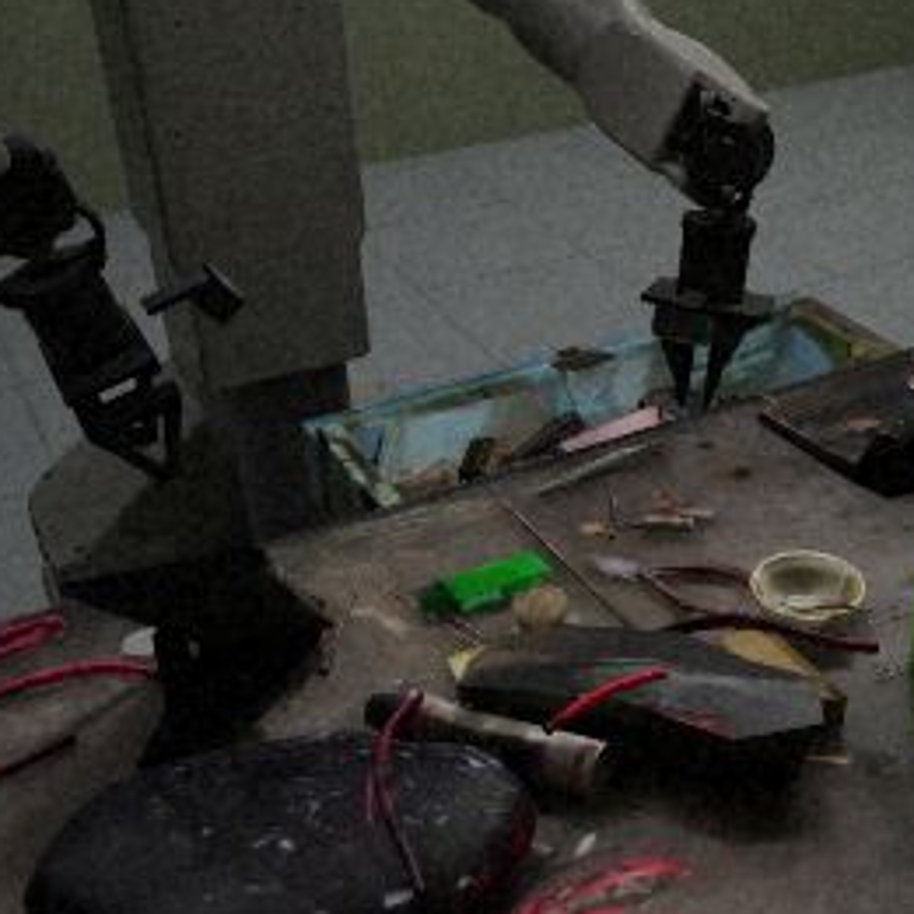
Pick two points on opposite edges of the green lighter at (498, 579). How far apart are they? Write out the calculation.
True span ~ 8.4 cm
Endpoints: (420, 606), (545, 564)
Span in pixels = sqrt((545 - 420)**2 + (606 - 564)**2) = 132 px
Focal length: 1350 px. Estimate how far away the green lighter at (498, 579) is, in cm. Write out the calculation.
Depth = focal length * true span / span in pixels = 1350 * 8.4 / 132 = 85.9 cm
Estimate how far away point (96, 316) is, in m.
0.893
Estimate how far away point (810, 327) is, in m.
1.259
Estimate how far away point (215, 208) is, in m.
1.188
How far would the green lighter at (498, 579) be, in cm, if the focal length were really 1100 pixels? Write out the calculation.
Depth = focal length * true span / span in pixels = 1100 * 8.4 / 132 = 70.0 cm
